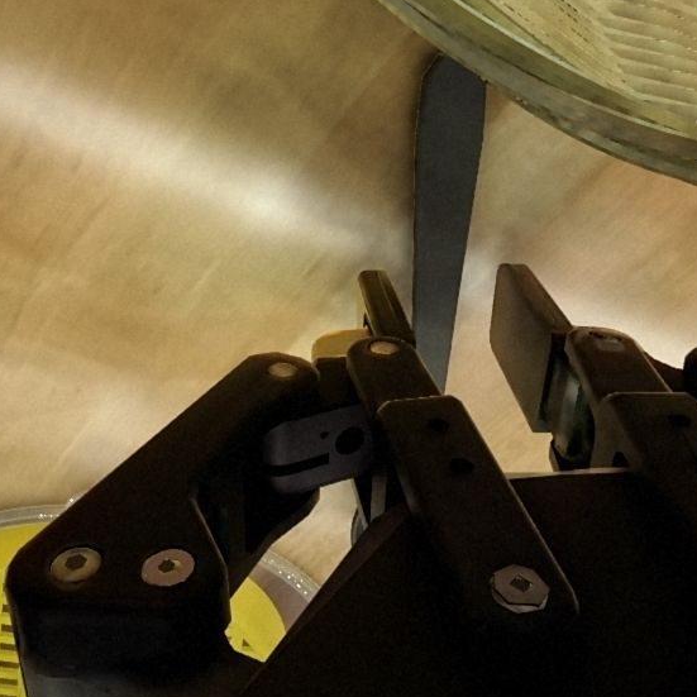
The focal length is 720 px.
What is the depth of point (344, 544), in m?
0.230
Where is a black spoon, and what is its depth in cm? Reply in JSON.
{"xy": [433, 326], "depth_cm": 17.1}
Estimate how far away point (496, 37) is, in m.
0.081
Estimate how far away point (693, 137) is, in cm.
8.9
